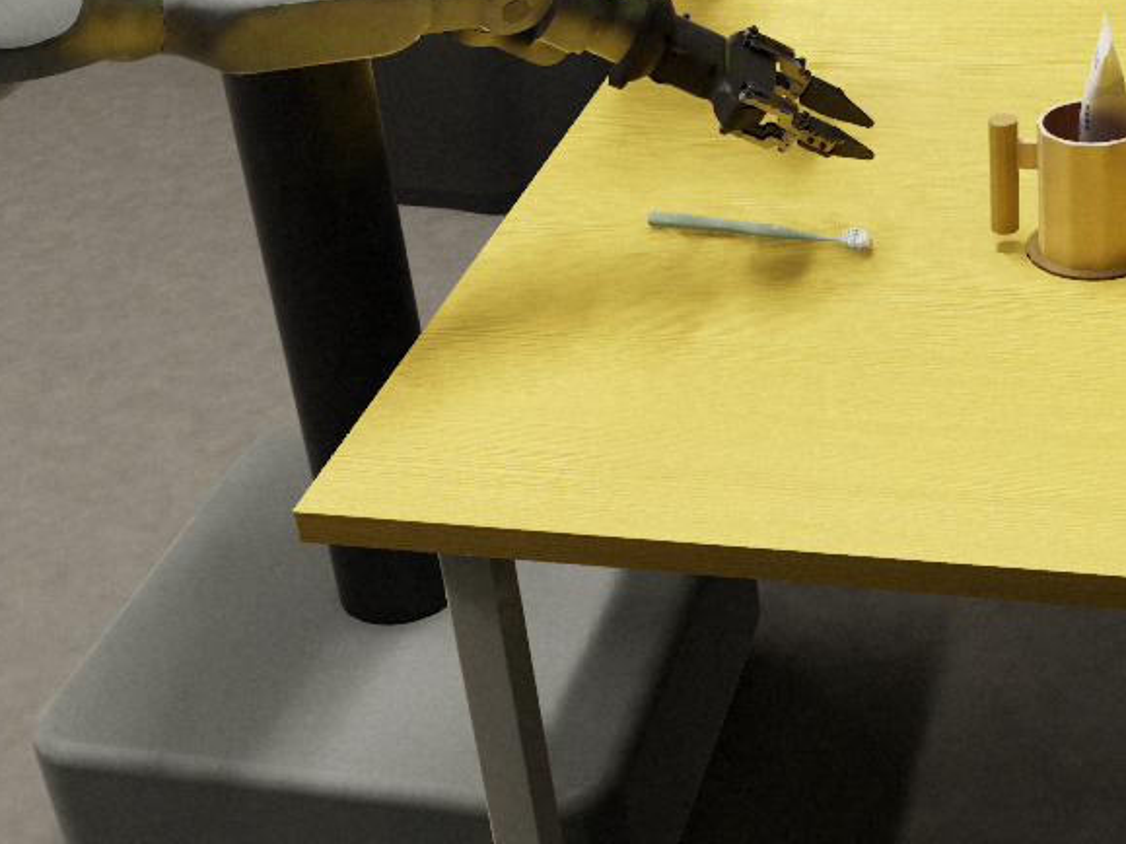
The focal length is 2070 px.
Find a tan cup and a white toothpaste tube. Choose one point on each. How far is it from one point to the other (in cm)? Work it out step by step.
Tan cup: pixel (1078, 189), depth ≈ 150.0 cm
White toothpaste tube: pixel (1101, 88), depth ≈ 148.3 cm
Gap across the image ≈ 7.3 cm
Depth gap = 150.0 − 148.3 = 1.7 cm
Straight-line distance = √(gap across the image² + depth gap²) = √(7.3² + 1.7²) = 7.5 cm
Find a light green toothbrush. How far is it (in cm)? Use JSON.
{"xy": [679, 222], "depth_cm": 164.8}
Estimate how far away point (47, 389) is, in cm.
301.9
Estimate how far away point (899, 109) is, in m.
1.82
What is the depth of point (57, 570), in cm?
261.7
